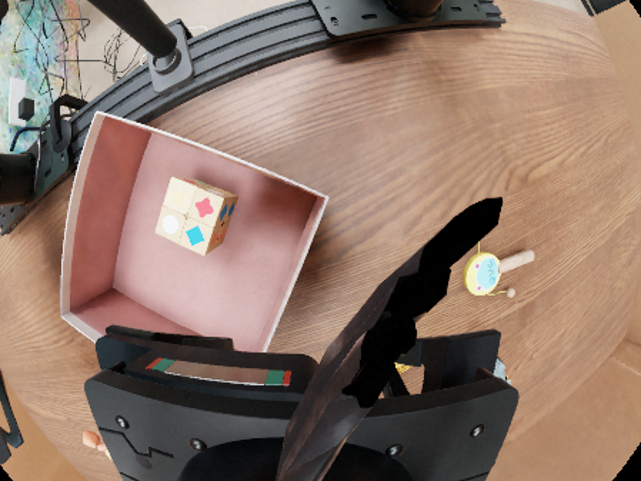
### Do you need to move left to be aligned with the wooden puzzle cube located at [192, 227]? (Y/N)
Y.

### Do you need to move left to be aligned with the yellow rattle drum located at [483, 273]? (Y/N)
N.

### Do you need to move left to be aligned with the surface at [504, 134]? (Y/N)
N.

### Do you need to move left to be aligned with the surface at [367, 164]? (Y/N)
N.

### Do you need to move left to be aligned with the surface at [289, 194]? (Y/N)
Y.

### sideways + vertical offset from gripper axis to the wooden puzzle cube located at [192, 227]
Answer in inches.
Move the gripper 3.6 in left and 2.8 in up.

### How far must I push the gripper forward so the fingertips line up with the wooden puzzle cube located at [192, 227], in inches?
2.3 in more.

